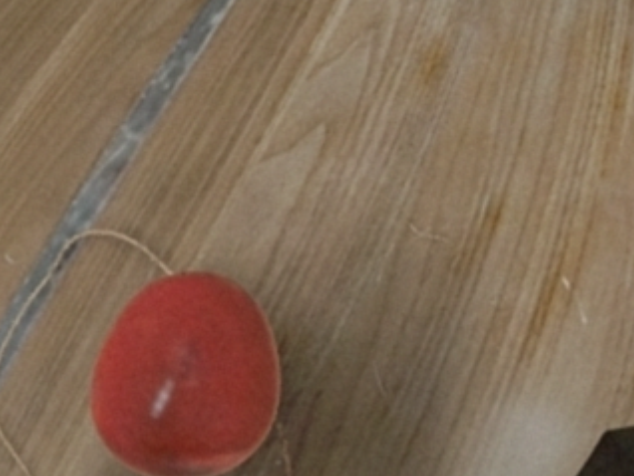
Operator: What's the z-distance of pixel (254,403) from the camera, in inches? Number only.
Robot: 8.5
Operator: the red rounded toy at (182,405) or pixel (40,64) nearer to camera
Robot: red rounded toy at (182,405)
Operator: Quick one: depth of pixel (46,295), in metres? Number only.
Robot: 0.298
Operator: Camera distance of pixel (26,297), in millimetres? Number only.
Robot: 299
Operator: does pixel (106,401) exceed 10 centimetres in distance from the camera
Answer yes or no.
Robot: yes
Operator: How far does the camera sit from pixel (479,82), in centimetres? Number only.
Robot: 31.4
